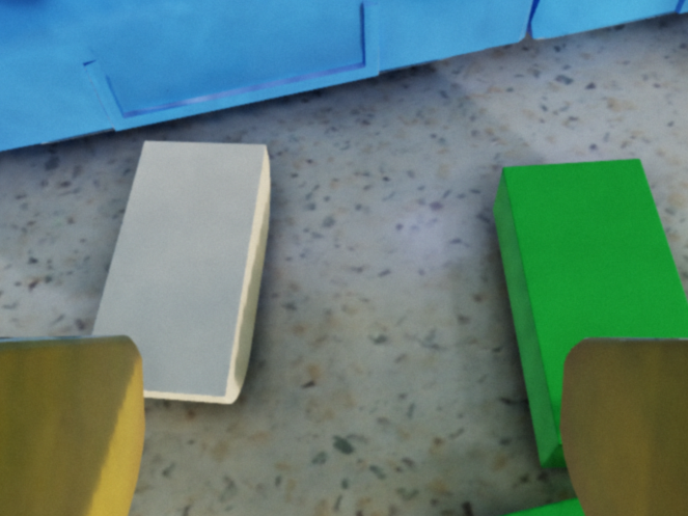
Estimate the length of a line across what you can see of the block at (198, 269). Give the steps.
Actual size ≈ 3.5 cm
Endpoints: (113, 257), (261, 279)
Size in the image = sqrt((261 - 113)^2 + (279 - 257)^2) = 150 px
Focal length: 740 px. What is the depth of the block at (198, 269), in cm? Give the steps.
Depth = focal length * actual size / size in the image = 740 * 3.5 / 150 = 17.3 cm
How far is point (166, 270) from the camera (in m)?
0.167
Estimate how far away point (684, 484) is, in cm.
5.9
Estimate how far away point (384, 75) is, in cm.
22.6
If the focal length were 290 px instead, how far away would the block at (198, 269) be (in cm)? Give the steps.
Depth = focal length * actual size / size in the image = 290 * 3.5 / 150 = 6.8 cm
